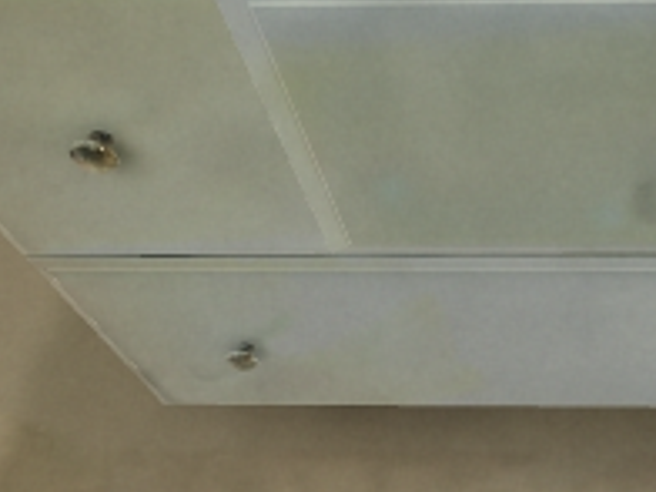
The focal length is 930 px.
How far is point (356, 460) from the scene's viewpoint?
3.672 ft

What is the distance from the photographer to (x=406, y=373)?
3.144 ft

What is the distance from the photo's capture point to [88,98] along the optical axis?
68.3cm

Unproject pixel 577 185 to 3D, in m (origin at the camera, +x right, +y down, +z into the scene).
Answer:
(0.093, -0.023, 0.338)

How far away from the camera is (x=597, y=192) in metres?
0.339

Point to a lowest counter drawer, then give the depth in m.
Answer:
(503, 309), 0.825 m

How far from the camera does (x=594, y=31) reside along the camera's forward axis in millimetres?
275

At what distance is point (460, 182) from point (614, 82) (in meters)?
0.079

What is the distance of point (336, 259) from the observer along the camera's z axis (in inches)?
31.86

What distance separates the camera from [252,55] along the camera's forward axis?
0.320 m

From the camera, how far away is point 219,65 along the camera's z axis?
2.066 feet

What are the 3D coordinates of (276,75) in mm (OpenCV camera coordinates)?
(-14, -56, 323)
